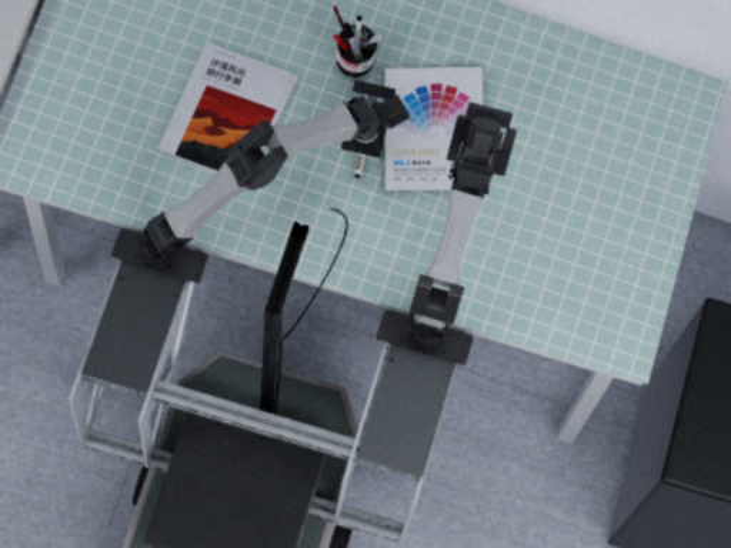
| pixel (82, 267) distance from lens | 516 centimeters |
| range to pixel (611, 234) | 449 centimeters |
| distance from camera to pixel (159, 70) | 455 centimeters |
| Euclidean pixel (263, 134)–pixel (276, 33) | 55 centimeters |
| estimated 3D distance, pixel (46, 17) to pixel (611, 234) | 135 centimeters |
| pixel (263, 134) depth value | 411 centimeters |
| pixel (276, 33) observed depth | 460 centimeters |
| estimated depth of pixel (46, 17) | 457 centimeters |
